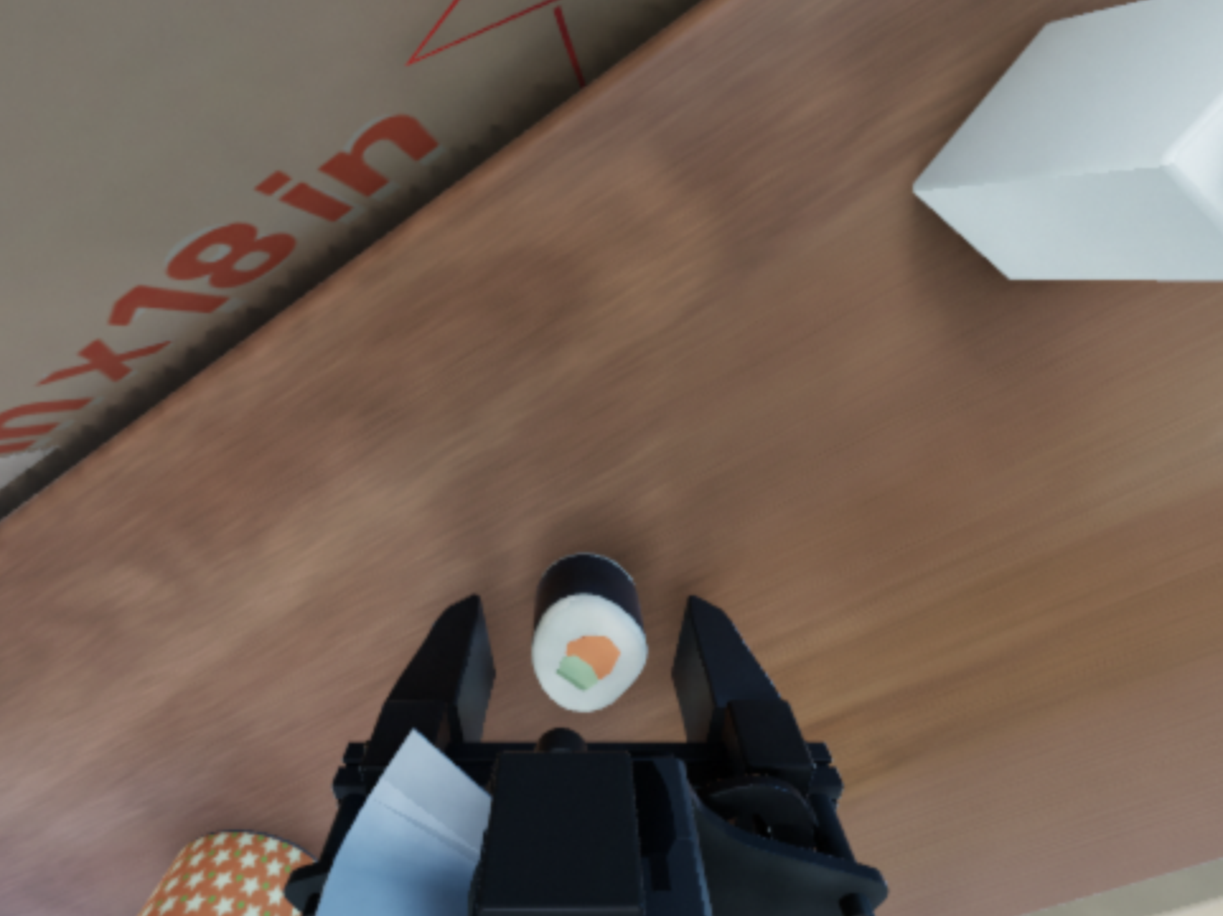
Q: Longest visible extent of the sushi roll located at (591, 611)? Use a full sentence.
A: The object referred to as the sushi roll located at (591, 611) is roughly 4.1 centimeters long.
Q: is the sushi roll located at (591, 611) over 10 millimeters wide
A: yes
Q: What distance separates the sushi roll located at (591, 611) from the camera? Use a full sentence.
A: Seen from the camera, the sushi roll located at (591, 611) lies at a depth of 14.0 centimeters.
